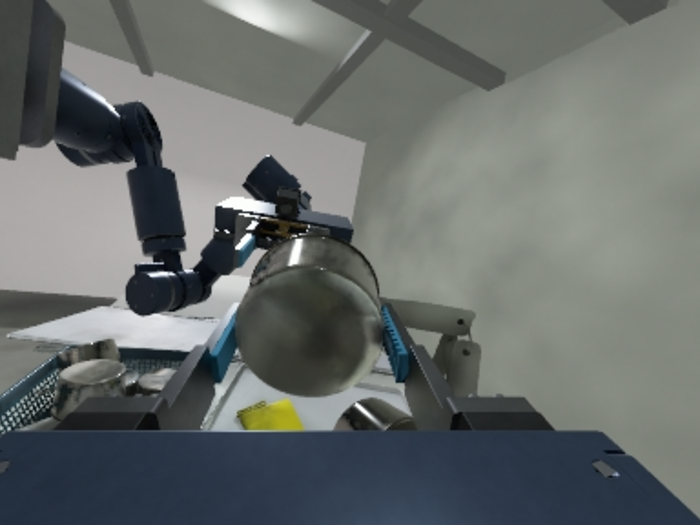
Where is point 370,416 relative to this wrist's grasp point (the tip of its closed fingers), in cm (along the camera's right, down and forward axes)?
(3.7, 7.3, 2.7)

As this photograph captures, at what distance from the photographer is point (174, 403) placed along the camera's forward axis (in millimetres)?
89

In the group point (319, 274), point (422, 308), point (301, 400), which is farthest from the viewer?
point (301, 400)

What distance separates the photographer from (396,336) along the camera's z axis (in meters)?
0.145

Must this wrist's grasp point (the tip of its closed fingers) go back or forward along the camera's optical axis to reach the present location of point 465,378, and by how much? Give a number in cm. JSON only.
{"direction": "forward", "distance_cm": 2.0}

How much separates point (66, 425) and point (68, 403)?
423 mm

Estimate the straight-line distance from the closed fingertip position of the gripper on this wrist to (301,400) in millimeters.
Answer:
525

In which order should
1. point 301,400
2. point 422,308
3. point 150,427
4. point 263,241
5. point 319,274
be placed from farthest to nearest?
1. point 301,400
2. point 263,241
3. point 422,308
4. point 319,274
5. point 150,427

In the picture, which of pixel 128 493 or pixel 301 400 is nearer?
pixel 128 493

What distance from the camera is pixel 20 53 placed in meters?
0.253

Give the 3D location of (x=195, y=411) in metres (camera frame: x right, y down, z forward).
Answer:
(-0.061, 0.057, 0.105)

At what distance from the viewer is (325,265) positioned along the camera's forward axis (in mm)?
139

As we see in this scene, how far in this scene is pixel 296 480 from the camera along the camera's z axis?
0.063 meters

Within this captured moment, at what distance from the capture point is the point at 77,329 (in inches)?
24.98

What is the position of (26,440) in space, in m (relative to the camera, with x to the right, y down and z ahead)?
(-0.083, 0.045, 0.064)

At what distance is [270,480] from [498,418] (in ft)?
0.213

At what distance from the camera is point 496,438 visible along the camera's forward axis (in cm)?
7.9

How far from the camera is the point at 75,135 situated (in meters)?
0.383

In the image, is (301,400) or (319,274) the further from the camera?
(301,400)

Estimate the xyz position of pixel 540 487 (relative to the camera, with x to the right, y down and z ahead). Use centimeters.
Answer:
(4.0, 4.9, 6.8)

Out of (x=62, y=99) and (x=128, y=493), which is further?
(x=62, y=99)

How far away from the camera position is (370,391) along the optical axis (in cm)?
73.3

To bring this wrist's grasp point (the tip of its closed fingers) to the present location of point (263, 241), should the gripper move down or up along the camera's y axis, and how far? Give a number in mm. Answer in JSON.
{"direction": "up", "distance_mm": 58}

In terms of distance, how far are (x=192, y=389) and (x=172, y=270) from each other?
0.479 metres

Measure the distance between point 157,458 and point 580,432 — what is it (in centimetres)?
10.7

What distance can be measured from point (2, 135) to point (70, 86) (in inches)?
5.96

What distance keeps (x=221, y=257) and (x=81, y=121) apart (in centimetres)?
28.3
